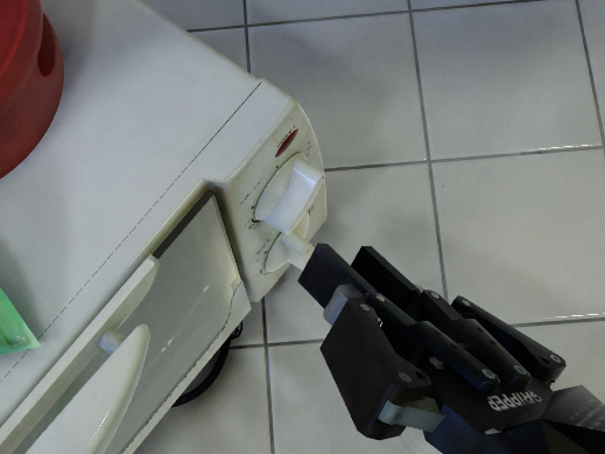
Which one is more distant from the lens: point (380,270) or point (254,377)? Point (254,377).
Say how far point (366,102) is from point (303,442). About 0.226 m.
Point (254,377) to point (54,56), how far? About 0.253 m.
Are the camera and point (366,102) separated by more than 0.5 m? Yes.
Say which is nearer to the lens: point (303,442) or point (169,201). Point (169,201).
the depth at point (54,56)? About 0.451 m.
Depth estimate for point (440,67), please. About 0.696 m.
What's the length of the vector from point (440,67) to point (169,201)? About 0.304 m.
